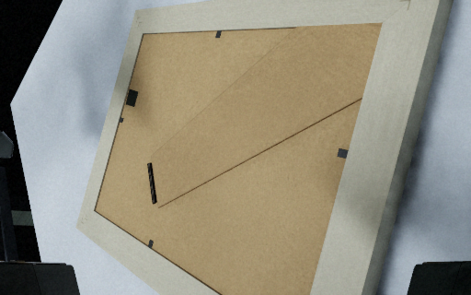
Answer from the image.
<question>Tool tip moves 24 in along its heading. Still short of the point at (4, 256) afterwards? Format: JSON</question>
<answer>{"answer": false}</answer>
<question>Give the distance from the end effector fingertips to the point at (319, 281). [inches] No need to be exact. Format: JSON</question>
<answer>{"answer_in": 3}</answer>
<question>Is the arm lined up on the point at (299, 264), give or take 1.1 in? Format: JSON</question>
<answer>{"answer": false}</answer>
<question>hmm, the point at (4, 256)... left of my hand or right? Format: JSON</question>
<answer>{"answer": "left"}</answer>
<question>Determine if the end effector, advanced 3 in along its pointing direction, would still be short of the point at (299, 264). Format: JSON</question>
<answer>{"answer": false}</answer>
